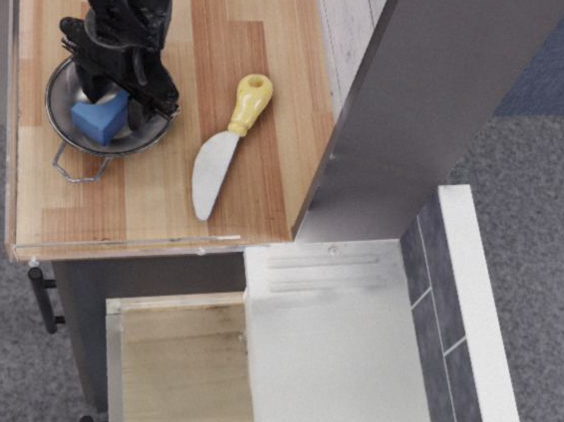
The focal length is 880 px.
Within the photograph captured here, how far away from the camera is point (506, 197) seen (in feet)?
4.617

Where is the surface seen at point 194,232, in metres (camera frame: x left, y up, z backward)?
(0.065, -0.016, -0.657)

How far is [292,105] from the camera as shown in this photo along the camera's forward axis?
0.715m

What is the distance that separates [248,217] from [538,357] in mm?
782

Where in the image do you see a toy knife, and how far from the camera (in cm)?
(204, 172), 67.3 cm

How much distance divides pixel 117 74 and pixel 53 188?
0.110 meters

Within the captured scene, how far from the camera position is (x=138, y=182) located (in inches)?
26.25

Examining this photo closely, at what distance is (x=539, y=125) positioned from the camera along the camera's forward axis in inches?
57.97

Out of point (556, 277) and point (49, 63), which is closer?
point (49, 63)

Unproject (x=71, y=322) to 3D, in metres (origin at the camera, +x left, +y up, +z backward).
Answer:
(0.195, -0.104, -0.820)

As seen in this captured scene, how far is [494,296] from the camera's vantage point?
133.5 centimetres

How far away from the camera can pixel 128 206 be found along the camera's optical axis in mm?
658

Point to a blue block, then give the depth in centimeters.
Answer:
[103,119], 64.2 centimeters

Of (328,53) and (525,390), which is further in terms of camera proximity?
(525,390)

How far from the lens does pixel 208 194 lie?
2.185 feet

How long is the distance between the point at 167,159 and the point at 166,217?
48 millimetres

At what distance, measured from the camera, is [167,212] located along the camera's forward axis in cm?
66.0

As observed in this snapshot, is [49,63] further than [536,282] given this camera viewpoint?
No

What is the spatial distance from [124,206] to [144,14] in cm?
17.4
